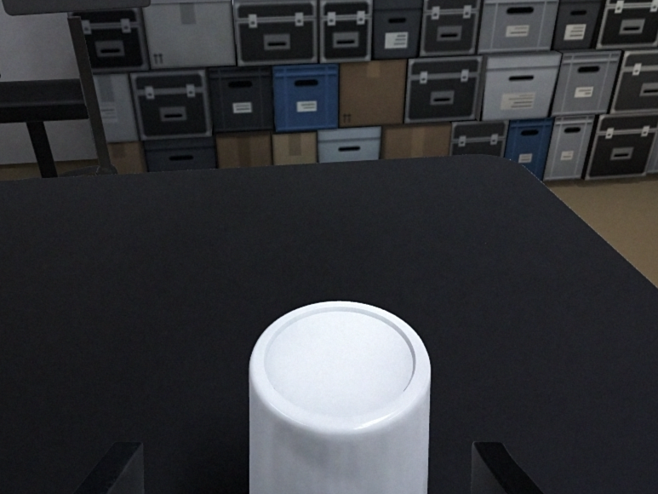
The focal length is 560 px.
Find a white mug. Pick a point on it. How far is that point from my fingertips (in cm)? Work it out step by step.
Where the fingertips would meet: pixel (308, 457), depth ≈ 15.8 cm
White mug: pixel (356, 479), depth ≈ 19.3 cm
Forward = object depth - fingertip depth = 19.3 - 15.8 = 3.5 cm
Right of the fingertips ≈ 1.7 cm
Down from the fingertips ≈ 2.3 cm
Straight-line distance = sqrt(forward^2 + right^2 + down^2) = sqrt(3.5^2 + 1.7^2 + 2.3^2) = 4.5 cm
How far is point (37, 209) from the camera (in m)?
0.599
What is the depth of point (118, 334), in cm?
41.9
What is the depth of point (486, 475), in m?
0.132
